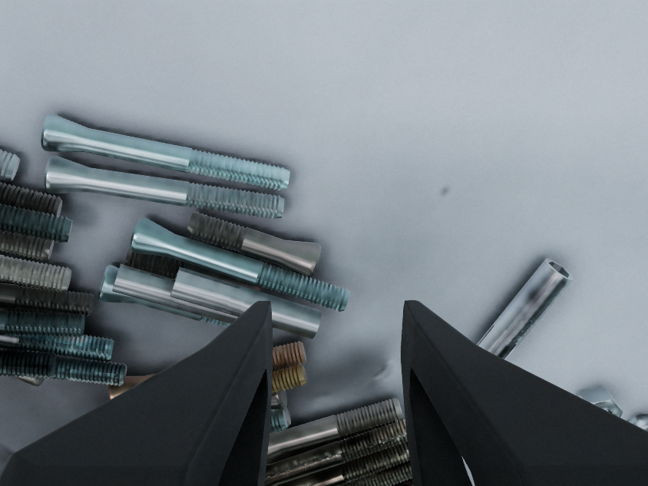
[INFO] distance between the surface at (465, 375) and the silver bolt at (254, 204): 12.4 cm.
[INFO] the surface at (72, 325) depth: 22.1 cm.
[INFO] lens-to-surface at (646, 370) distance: 25.8 cm.
